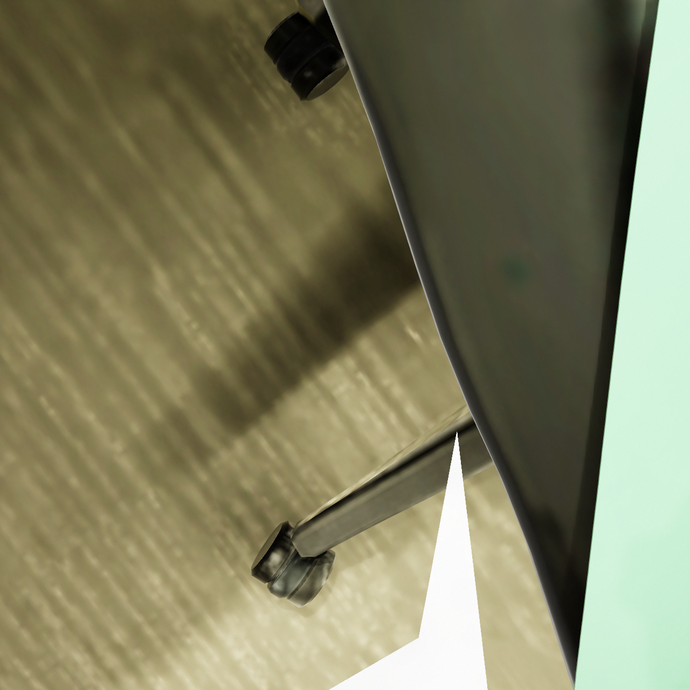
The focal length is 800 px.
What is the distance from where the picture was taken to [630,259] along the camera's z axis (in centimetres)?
17.6

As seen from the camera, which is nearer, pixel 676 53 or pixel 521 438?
pixel 676 53

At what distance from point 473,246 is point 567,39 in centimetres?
5.3

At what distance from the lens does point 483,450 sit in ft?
1.901

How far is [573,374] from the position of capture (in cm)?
19.8

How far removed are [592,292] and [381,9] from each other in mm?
86

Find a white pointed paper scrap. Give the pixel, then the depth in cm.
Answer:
[445, 637], 8.9 cm

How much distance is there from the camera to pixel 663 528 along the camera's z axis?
17.9cm

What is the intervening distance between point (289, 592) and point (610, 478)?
488 millimetres

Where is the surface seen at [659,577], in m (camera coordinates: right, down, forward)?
(0.071, 0.052, 0.180)

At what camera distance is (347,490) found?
61.3 centimetres

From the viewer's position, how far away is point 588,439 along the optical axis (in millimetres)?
199

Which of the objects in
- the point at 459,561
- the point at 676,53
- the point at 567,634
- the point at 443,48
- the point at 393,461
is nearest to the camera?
the point at 459,561

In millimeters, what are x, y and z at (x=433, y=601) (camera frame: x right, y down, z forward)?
(10, 28, 88)

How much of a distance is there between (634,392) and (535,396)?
2.9 centimetres

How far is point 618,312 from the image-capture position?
0.176 m

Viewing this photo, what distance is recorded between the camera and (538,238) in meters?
0.196

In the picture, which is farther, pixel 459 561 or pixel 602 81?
pixel 602 81
